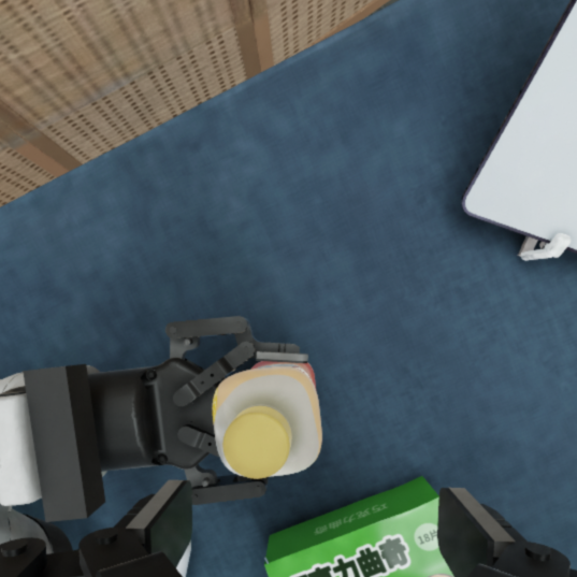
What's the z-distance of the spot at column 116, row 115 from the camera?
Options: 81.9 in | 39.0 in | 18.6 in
39.0 in
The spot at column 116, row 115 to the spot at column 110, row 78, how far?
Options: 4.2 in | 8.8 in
4.2 in
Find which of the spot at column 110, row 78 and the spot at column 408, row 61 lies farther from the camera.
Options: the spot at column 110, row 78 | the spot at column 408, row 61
the spot at column 110, row 78
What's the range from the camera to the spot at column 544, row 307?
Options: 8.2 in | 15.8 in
15.8 in
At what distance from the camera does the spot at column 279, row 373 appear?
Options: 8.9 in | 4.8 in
8.9 in
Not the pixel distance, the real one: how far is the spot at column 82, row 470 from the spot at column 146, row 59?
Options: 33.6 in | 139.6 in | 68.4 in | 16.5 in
33.6 in
